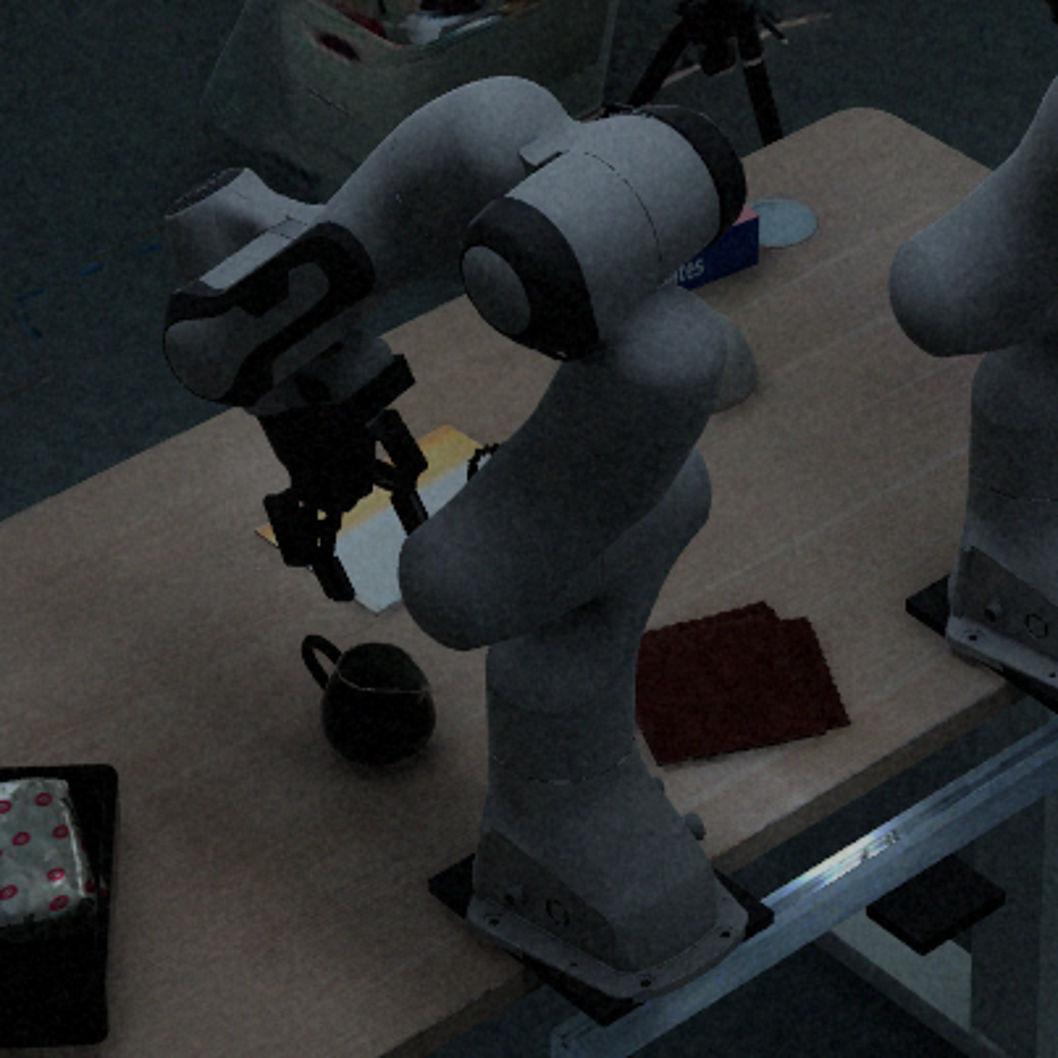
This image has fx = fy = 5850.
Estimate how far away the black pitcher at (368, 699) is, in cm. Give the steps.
Real size ≈ 9.8 cm
Endpoints: (368, 643), (368, 766)
Apparent size = 766 - 643 = 123 px
Distance = focal length * real size / apparent size = 5850 * 9.8 / 123 = 466.1 cm
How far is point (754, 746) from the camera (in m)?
4.573
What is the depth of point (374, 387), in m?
4.388
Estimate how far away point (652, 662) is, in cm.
465.3
